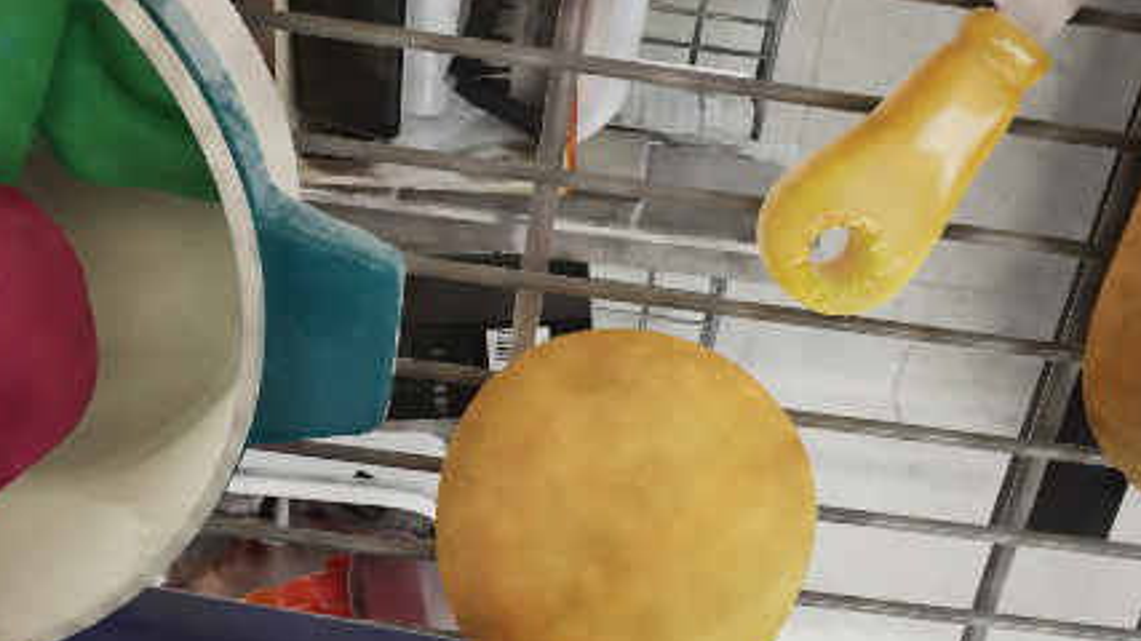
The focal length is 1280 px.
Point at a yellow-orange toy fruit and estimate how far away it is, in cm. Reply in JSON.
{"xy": [629, 532], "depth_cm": 18.7}
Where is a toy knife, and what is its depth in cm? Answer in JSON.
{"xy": [907, 140], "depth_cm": 20.9}
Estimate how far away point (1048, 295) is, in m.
1.007
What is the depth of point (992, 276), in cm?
100.1
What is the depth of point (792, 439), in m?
0.205
